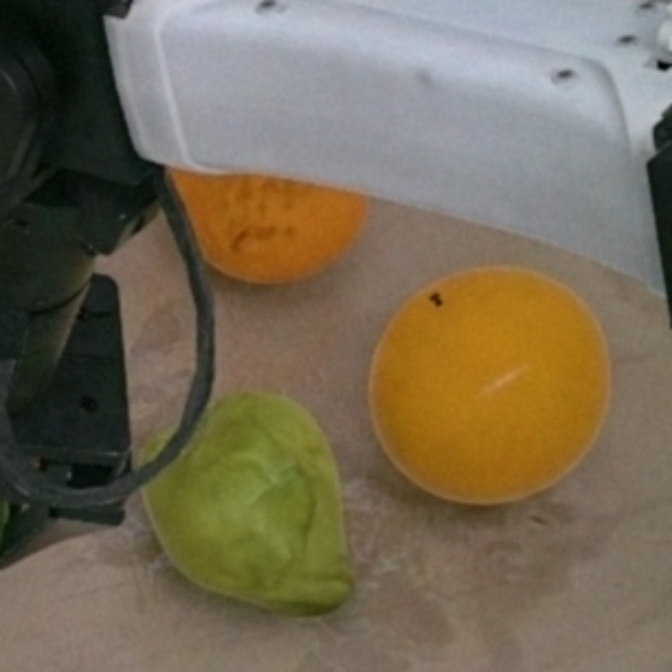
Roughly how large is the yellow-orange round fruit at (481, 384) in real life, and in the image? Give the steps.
Physical size ≈ 7.7 cm
Endpoints: (368, 384), (609, 384)
Size in pixels = 609 − 368 = 241 px
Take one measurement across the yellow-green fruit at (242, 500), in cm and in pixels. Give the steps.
Physical size ≈ 6.7 cm
Endpoints: (225, 397), (260, 605)
Size in pixels = √((260 − 225)² + (605 − 397)²) = 211 px
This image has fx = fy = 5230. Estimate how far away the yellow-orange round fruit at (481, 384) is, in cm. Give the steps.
Depth = focal length × physical size ÷ size in pixels = 5230 × 7.7 ÷ 241 = 167.1 cm
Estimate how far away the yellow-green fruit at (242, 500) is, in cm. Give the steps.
Depth = focal length × physical size ÷ size in pixels = 5230 × 6.7 ÷ 211 = 166.1 cm
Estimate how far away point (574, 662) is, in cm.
167.0
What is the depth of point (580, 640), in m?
1.676
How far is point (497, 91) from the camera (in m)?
1.263
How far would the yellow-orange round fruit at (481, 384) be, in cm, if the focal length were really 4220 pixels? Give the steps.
Depth = focal length × physical size ÷ size in pixels = 4220 × 7.7 ÷ 241 = 134.8 cm
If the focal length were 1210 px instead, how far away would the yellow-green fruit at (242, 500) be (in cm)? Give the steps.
Depth = focal length × physical size ÷ size in pixels = 1210 × 6.7 ÷ 211 = 38.4 cm
